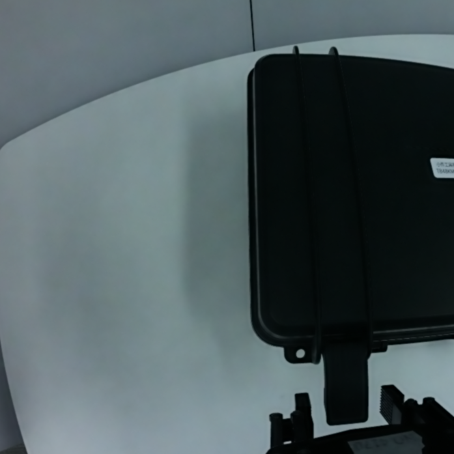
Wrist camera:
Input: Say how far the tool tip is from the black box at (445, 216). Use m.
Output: 0.132 meters
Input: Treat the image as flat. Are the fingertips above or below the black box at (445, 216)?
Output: below
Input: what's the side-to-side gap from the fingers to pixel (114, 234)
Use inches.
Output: left: 8.0 inches
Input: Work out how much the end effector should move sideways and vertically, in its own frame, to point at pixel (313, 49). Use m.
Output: right: 0.011 meters; up: 0.346 meters
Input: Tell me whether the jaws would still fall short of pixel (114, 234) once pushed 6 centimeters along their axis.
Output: yes
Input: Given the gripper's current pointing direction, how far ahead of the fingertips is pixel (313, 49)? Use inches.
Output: 8.0 inches
